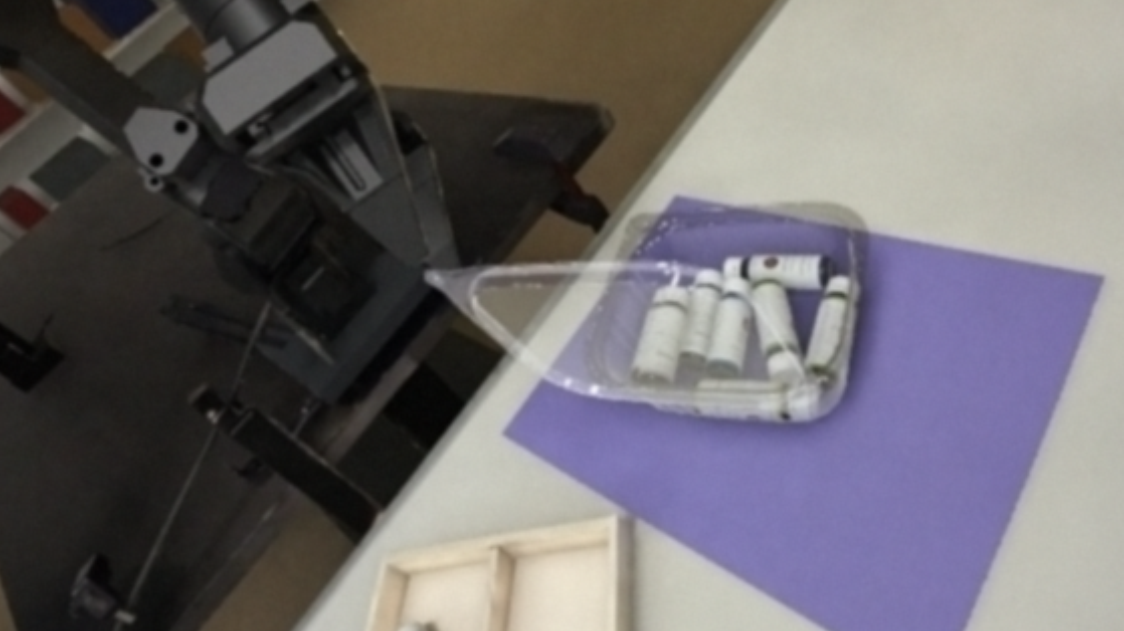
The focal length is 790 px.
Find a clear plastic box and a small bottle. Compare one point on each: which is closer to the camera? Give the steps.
Clear plastic box: at (614, 336), depth ≈ 40.6 cm
Small bottle: at (815, 278), depth ≈ 54.7 cm
Depths: 40.6 < 54.7
Closer: clear plastic box
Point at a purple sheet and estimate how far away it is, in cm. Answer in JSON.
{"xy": [929, 386], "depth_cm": 47.6}
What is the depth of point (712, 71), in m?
2.11
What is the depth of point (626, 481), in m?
0.53
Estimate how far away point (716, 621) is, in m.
0.44
